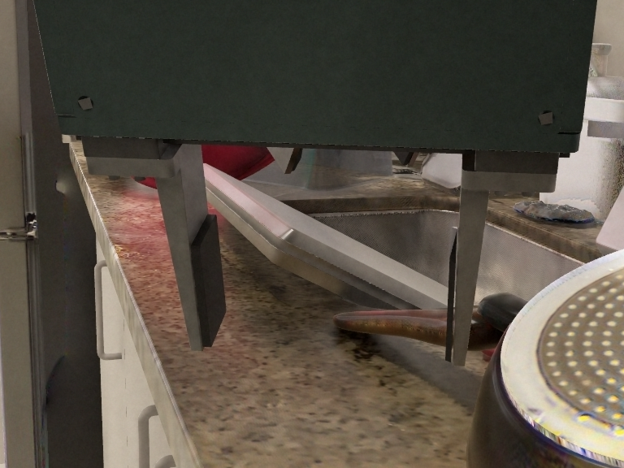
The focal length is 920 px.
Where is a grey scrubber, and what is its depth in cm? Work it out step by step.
Position in the image: (558, 216)
Edges: (513, 207), (594, 218)
Apparent size = √((594 - 513)² + (218 - 207)²) = 82 px
Physical size ≈ 9.4 cm
Distance from the camera = focal length × physical size / apparent size = 920 × 9.4 / 82 = 105.5 cm
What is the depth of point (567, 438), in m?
0.336
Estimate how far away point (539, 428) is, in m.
0.346
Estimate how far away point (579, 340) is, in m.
0.395
